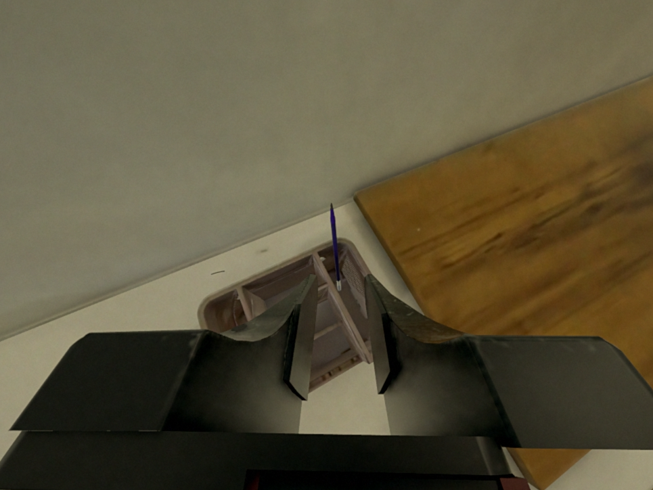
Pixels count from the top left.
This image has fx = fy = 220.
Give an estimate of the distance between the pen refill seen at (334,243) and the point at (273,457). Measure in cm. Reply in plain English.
The distance from the pen refill seen at (334,243) to the point at (273,457) is 17.1 centimeters.

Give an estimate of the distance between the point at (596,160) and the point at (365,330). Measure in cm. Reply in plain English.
The distance from the point at (596,160) to the point at (365,330) is 44.6 centimeters.

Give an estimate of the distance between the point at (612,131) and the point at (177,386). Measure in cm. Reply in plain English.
The distance from the point at (612,131) to the point at (177,386) is 62.9 centimeters.

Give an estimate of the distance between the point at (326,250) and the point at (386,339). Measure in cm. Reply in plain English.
The distance from the point at (326,250) to the point at (386,339) is 12.9 centimeters.

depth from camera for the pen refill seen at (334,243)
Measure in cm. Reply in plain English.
In camera coordinates, the pen refill seen at (334,243) has a depth of 19.3 centimeters.

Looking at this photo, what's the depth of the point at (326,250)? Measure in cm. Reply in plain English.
The point at (326,250) appears at a camera distance of 20.4 centimeters.

